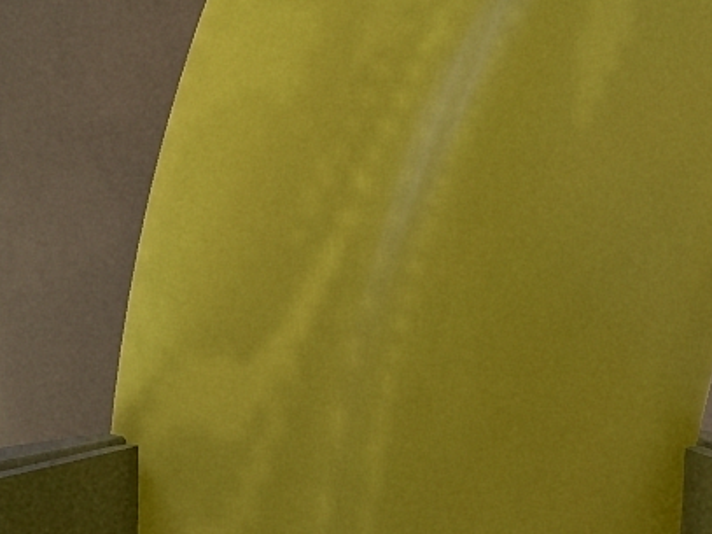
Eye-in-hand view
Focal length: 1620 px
| farther object (point column 21, row 358 | point column 289, row 517) | Point column 21, row 358 |
| line length point column 585, row 323 to point column 21, row 358 | 8.4 cm |
| estimated depth of point column 585, row 323 | 9.2 cm |
| deeper object, point column 109, row 0 vs point column 600, row 128 | Point column 109, row 0 |
| depth at point column 284, row 319 | 9.2 cm |
| measured depth of point column 244, row 65 | 9.5 cm |
| point column 109, row 0–point column 289, row 517 distance | 9.9 cm |
